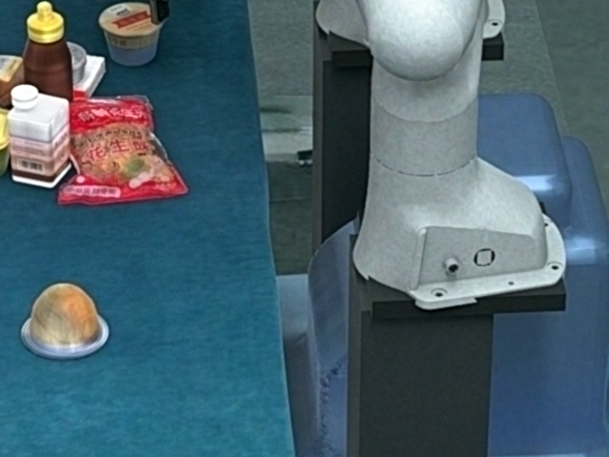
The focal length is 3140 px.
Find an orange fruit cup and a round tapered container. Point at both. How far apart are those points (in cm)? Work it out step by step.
Orange fruit cup: at (67, 310), depth ≈ 322.8 cm
Round tapered container: at (140, 41), depth ≈ 368.5 cm
Offset in the image plane ≈ 30.4 cm
Depth offset = 368.5 - 322.8 = 45.7 cm
Straight-line distance = sqrt(offset in the image plane^2 + depth offset^2) = sqrt(30.4^2 + 45.7^2) = 54.9 cm
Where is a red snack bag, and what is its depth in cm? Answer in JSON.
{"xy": [108, 172], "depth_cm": 348.6}
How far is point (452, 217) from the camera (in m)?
3.251
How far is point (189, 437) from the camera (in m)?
3.126
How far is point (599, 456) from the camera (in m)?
3.666
